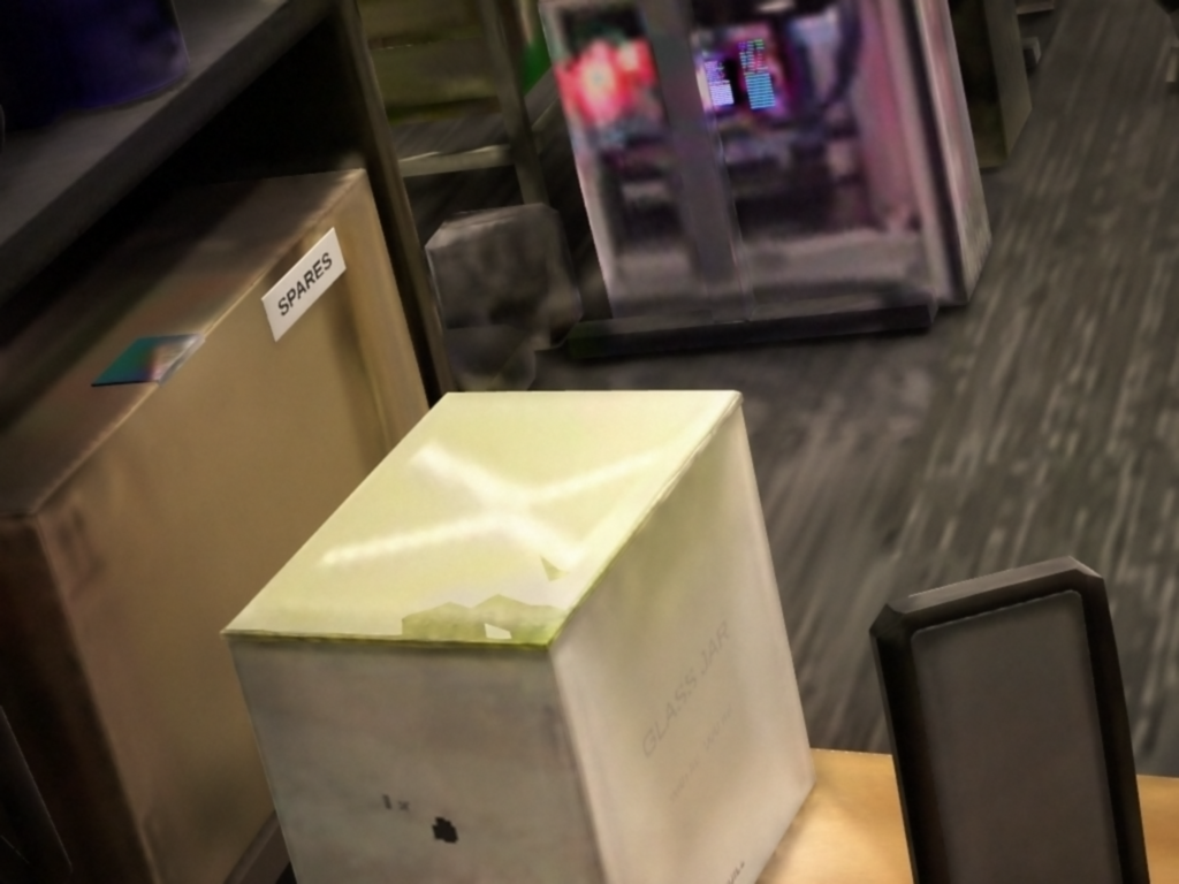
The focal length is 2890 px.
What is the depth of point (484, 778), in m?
0.869
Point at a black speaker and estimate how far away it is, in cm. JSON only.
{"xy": [1005, 699], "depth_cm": 77.4}
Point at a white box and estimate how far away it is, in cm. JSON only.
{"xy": [481, 716], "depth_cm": 85.8}
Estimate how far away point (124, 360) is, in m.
1.542
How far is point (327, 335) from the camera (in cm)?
169.7
